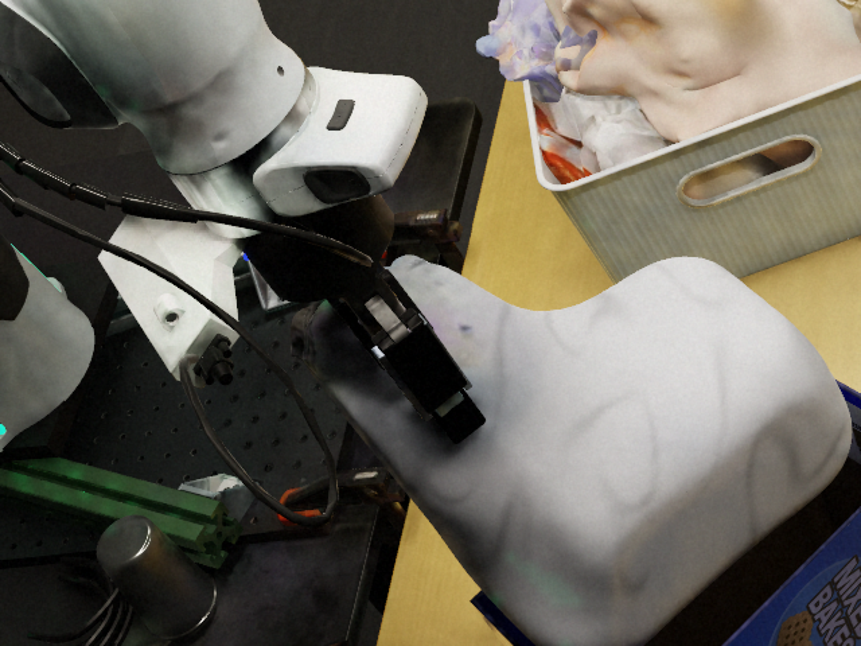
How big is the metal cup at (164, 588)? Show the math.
True size ≈ 10.7 cm
Endpoints: (106, 530), (201, 625)
Size in the image = sqrt((201 - 106)^2 + (625 - 530)^2) = 134 px
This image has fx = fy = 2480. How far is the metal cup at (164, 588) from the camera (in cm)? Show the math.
Depth = focal length * true size / size in the image = 2480 * 10.7 / 134 = 198.0 cm
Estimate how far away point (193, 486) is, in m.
1.95
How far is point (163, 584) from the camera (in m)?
1.88
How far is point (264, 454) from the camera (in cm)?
198.3
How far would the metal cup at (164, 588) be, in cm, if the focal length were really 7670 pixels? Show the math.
Depth = focal length * true size / size in the image = 7670 * 10.7 / 134 = 612.5 cm
